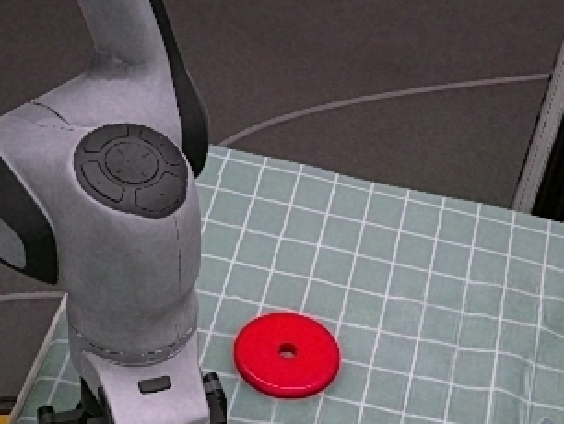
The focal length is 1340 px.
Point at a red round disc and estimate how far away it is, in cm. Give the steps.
Location: (297, 373)
Endpoints: (234, 356), (340, 356)
Apparent span = 340 - 234 = 106 px
Physical span ≈ 9.8 cm
Depth = focal length × physical span / apparent span = 1340 × 9.8 / 106 = 123.9 cm
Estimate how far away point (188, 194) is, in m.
0.815
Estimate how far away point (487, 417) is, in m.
1.231
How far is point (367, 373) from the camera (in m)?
1.249
